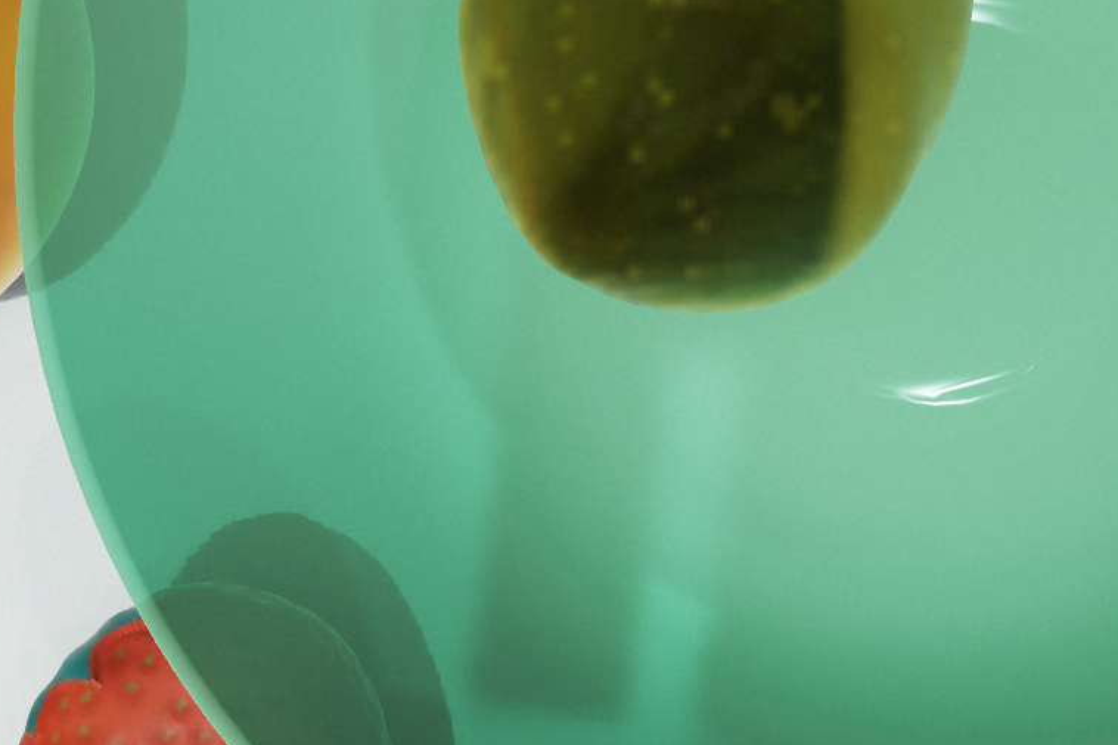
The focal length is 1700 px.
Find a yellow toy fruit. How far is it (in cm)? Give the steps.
Position in the image: (760, 112)
Endpoints: (461, 71), (961, 71)
Size in the image = 961 - 461 = 500 px
Real size ≈ 5.2 cm
Depth = focal length · real size / size in the image = 1700 · 5.2 / 500 = 17.7 cm
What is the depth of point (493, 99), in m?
0.175
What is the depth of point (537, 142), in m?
0.170
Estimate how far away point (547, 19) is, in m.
0.166
